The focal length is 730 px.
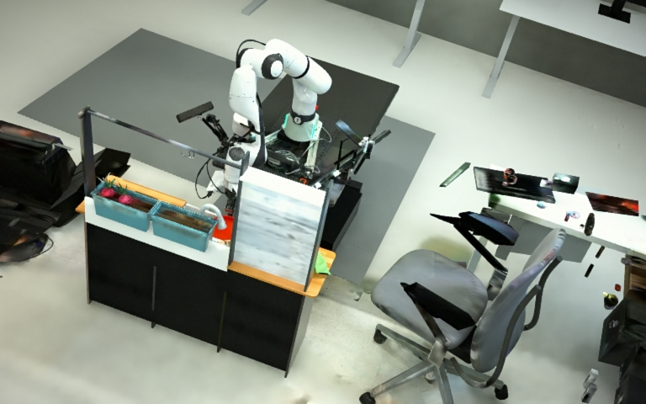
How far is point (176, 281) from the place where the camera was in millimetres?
3237

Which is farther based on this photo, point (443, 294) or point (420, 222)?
point (420, 222)

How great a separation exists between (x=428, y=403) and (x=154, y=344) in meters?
1.308

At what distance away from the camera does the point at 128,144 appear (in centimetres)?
452.0

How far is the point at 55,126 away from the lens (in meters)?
4.528

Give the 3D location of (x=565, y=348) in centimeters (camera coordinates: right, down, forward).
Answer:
(127.4, 77.1, 385.1)

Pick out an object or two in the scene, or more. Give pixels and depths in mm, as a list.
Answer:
- light blue planter [187, 225]: 2994 mm

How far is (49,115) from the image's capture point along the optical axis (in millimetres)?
4601

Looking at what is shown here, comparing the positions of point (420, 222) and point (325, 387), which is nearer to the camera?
point (325, 387)

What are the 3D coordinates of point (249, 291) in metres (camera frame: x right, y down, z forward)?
(-0.315, 0.383, 3.135)

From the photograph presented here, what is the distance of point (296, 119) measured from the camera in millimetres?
3436

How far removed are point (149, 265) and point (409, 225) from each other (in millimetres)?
1739

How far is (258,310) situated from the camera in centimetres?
318.4

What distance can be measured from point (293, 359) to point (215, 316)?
42.3 cm

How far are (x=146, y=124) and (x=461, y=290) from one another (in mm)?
2430

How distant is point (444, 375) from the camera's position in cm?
336.8

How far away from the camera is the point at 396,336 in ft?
11.655
